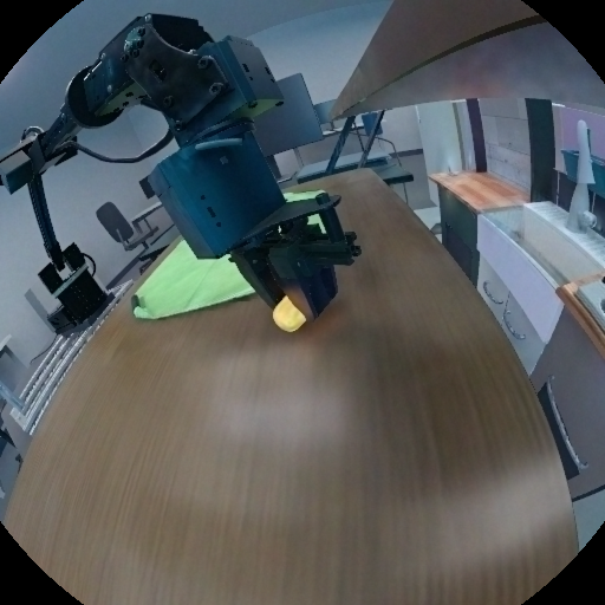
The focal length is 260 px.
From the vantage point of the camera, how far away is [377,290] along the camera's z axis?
0.165m

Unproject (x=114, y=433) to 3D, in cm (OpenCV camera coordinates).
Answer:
(-13.5, 9.4, 13.3)

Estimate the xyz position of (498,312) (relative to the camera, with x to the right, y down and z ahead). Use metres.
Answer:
(0.514, 0.026, 0.541)

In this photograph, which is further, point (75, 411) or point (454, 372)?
point (75, 411)

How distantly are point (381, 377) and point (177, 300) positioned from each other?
0.217m

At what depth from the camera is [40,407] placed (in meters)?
0.222

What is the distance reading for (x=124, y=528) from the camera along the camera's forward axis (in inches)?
2.97

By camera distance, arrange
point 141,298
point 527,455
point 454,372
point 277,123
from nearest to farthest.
point 527,455 < point 454,372 < point 141,298 < point 277,123

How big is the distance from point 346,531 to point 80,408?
0.809ft

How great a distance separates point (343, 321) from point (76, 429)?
0.245 metres

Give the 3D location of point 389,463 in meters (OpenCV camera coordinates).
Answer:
(0.034, 0.063, 0.082)

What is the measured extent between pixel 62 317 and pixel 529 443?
25.33 inches

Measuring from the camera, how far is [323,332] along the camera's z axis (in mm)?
151

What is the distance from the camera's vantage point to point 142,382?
0.550ft

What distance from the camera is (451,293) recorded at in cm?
13.9

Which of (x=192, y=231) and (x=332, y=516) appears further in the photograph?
(x=192, y=231)

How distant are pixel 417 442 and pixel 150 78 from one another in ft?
0.607

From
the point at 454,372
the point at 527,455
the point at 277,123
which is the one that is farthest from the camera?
the point at 277,123

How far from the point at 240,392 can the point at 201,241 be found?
0.276 ft

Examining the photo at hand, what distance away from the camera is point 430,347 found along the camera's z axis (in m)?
0.117

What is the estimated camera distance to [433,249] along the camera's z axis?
0.587 ft

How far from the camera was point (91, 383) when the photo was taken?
0.622ft
